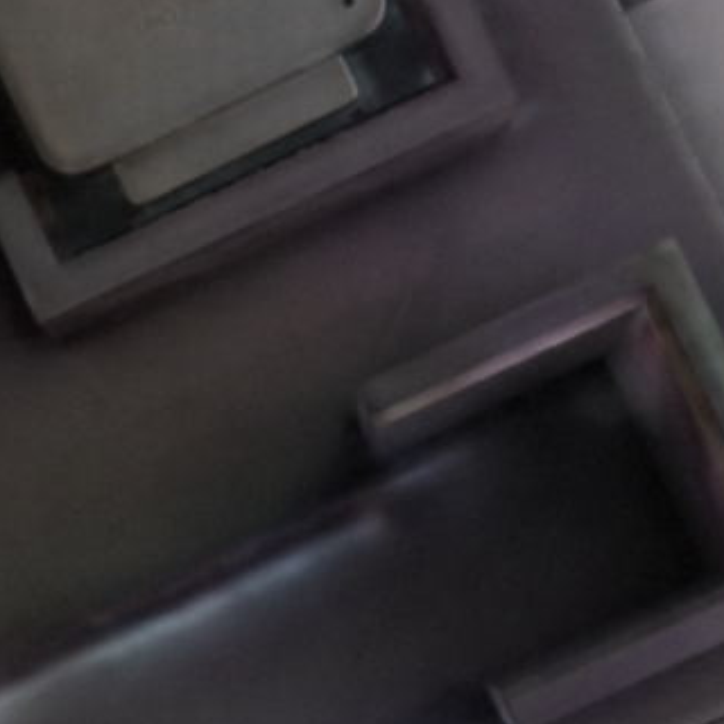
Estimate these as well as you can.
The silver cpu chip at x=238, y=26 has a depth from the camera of 226 mm.
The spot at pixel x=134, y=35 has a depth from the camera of 226 mm.
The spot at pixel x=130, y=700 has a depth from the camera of 231 mm.
